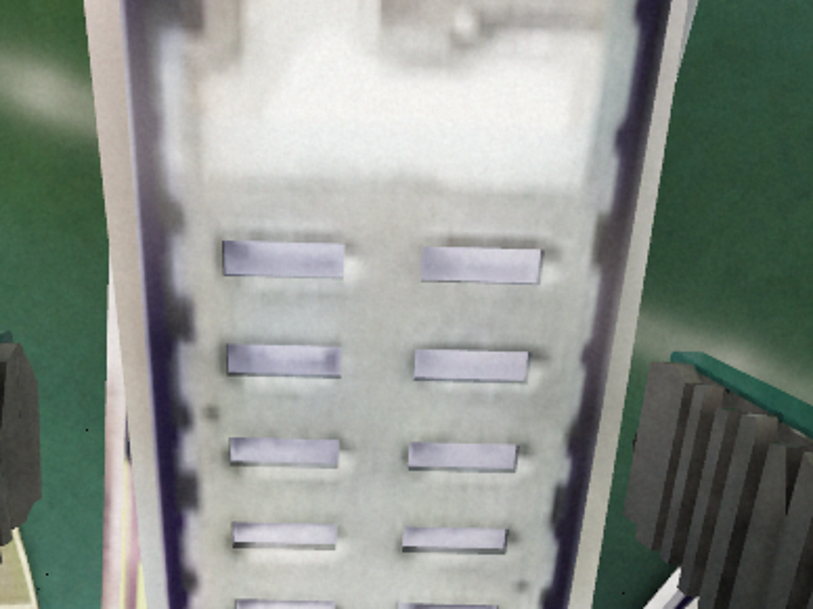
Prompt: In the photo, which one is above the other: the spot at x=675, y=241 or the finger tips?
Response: The spot at x=675, y=241 appears above the finger tips in the photo.

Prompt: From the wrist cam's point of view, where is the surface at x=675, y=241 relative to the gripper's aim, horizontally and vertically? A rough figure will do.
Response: 0.11 metres to the right and 0.01 metres up, roughly.

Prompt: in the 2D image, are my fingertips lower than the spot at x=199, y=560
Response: No.

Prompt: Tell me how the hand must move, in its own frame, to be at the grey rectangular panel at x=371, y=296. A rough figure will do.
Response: The move is 0.00 metres to the right, 0.01 metres up and 0.02 metres forward.

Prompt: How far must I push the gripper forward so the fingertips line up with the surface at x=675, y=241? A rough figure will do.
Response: 0.13 metres along the approach axis.

